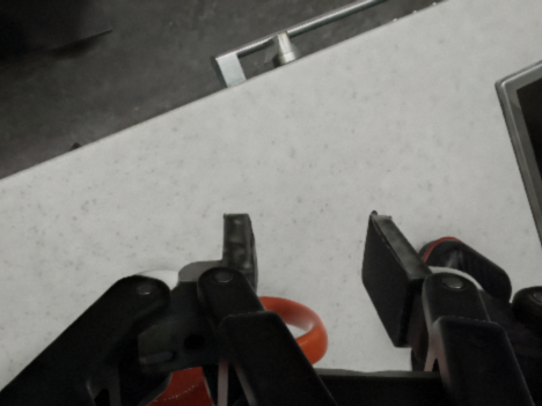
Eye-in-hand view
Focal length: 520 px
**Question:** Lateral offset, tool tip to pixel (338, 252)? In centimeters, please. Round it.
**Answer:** right: 5

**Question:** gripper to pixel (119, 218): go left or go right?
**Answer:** left

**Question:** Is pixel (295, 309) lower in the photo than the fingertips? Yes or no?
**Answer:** yes

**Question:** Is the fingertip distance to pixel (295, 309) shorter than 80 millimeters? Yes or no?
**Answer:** no

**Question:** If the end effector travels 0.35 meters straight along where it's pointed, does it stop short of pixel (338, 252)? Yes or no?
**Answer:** no

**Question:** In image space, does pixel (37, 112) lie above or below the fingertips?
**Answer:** above

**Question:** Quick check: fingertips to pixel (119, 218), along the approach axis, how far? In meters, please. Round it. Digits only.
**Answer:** 0.12

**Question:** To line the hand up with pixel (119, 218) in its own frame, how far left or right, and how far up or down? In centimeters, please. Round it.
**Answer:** left: 9, down: 5

